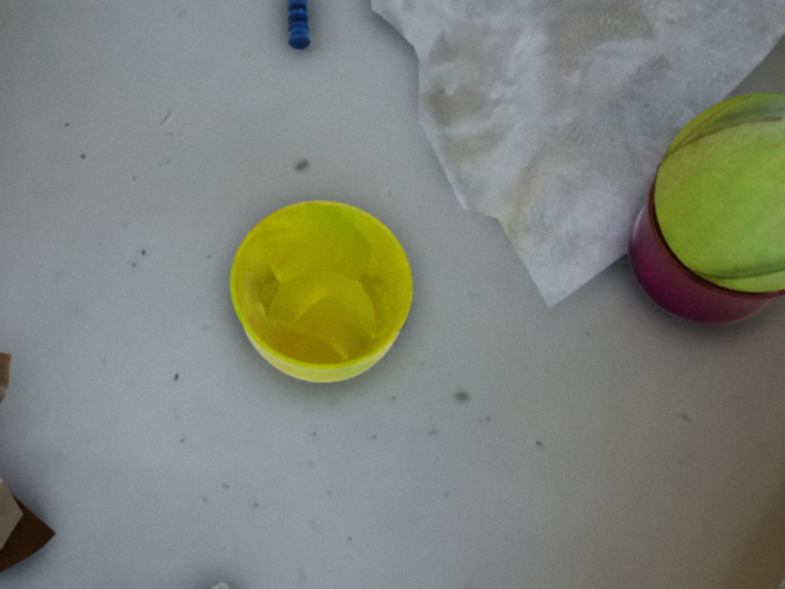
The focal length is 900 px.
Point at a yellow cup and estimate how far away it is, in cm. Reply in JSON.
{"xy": [292, 280], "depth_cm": 31.6}
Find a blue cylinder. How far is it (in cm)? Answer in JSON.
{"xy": [298, 7], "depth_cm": 35.7}
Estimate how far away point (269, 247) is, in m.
0.301
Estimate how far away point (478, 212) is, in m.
0.333
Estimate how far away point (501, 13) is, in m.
0.357
